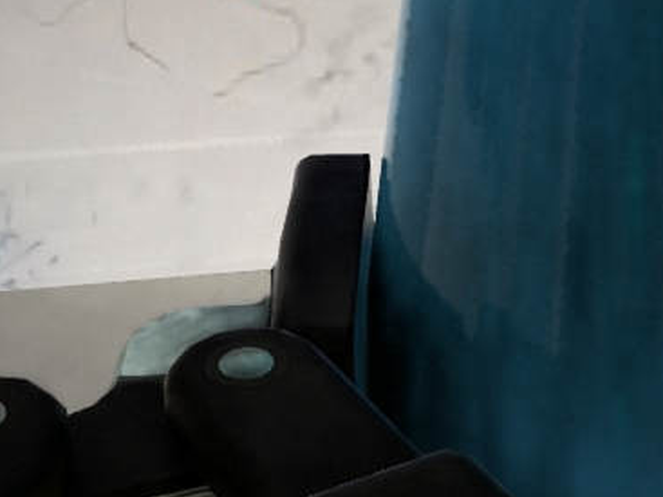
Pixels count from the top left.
**What's the z-distance of the point at (432, 459) from the camera? Use metres.**
About 0.095 meters.

**The point at (196, 58) is how far from the point at (47, 342)? Use metres.**
About 0.892 meters.

**Is the point at (196, 58) or the point at (494, 487) the nearer one?**
The point at (494, 487).

**Quick one: how much further out is the point at (47, 342) than the point at (629, 73)? Use metres.**
About 0.342 meters.

**What depth does the camera see the point at (237, 250) at? Use metres.**
About 1.362 meters.

**Determine whether the point at (62, 214) is positioned at a distance of less than 1.8 meters from the camera. (yes/no)**
Yes.

